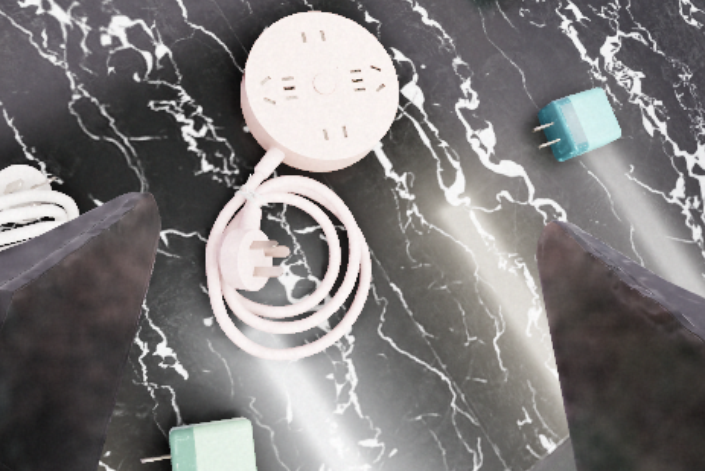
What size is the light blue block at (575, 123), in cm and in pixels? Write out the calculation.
Actual size ≈ 5.0 cm
Edge pixels: (546, 135), (611, 109)
Size in the image = √((611 − 546)² + (135 − 109)²) = 70 px
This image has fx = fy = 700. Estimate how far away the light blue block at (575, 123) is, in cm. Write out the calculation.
Depth = focal length × actual size ÷ size in the image = 700 × 5.0 ÷ 70 = 50.0 cm
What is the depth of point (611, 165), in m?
0.528
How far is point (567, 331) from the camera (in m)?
0.137
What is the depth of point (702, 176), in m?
0.549
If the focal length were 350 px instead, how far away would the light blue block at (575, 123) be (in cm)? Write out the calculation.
Depth = focal length × actual size ÷ size in the image = 350 × 5.0 ÷ 70 = 25.0 cm
